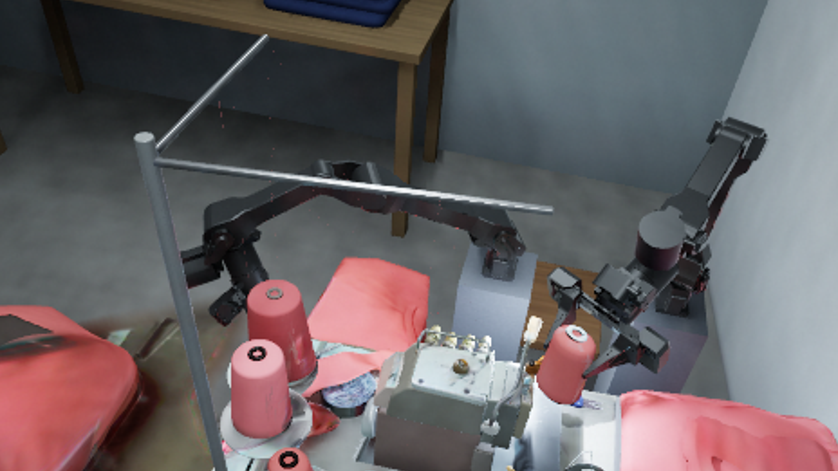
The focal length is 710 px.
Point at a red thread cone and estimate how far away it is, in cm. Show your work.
Pixel: (558, 385)
Opposite edges: (543, 357), (585, 371)
Size in pixels = sqrt((585 - 543)^2 + (371 - 357)^2) = 44 px
Real size ≈ 5.8 cm
Depth = focal length * real size / size in pixels = 710 * 5.8 / 44 = 93.6 cm
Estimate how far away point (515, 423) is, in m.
1.095
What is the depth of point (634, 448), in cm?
125.2
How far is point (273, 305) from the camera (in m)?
0.988
